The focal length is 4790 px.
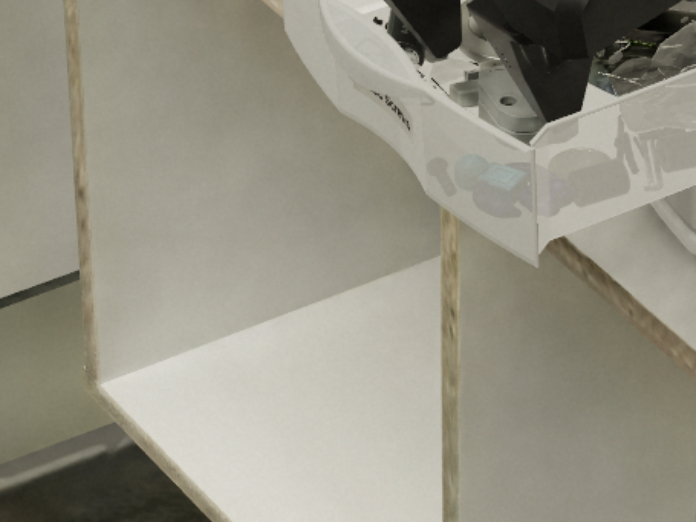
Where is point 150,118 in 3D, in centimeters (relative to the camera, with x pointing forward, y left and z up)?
(208.3, 8.6, 6.2)

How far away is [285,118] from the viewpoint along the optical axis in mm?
2126

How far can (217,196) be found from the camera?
2128mm

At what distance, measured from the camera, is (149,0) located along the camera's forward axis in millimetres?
2049

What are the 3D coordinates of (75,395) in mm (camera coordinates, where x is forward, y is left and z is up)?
(3008, 171, -84)

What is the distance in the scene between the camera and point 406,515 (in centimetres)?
206.7

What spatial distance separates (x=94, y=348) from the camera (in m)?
2.138

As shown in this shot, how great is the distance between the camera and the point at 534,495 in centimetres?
188.3

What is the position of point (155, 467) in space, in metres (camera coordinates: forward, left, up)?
(2.972, 0.119, -0.128)

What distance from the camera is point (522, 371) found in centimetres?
184.3

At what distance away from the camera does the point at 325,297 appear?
2.195 meters

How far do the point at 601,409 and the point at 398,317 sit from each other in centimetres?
31.5

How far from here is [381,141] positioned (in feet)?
7.102
